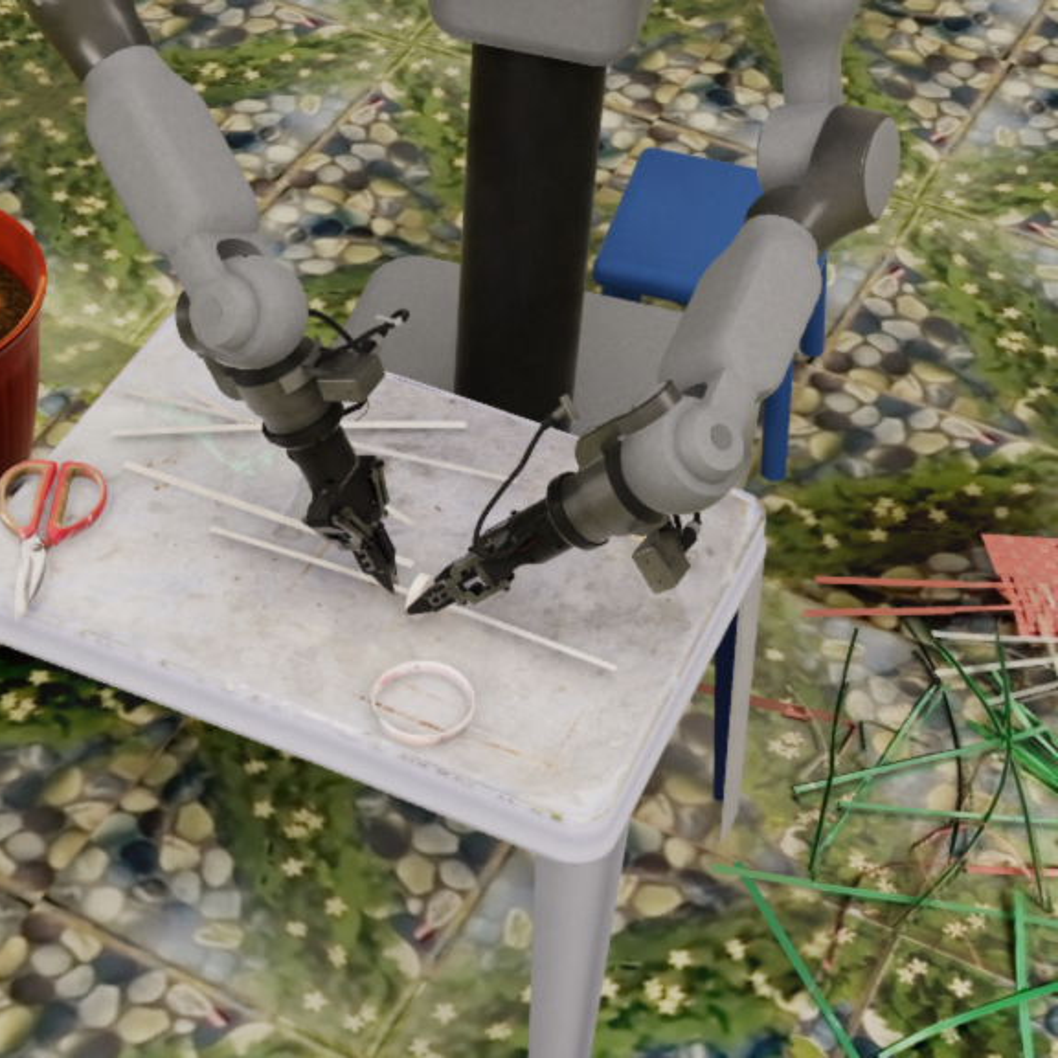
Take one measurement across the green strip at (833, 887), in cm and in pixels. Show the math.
Physical span ≈ 21.4 cm
Edge pixels: (712, 867), (916, 901)
Apparent span = √((916 − 712)² + (901 − 867)²) = 207 px
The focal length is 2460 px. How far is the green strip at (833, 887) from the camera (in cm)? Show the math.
Depth = focal length × physical span / apparent span = 2460 × 21.4 / 207 = 254.3 cm
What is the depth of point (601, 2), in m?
2.19
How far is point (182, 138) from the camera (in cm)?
204.6
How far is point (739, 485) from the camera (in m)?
2.84
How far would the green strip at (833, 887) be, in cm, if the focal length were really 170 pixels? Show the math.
Depth = focal length × physical span / apparent span = 170 × 21.4 / 207 = 17.6 cm
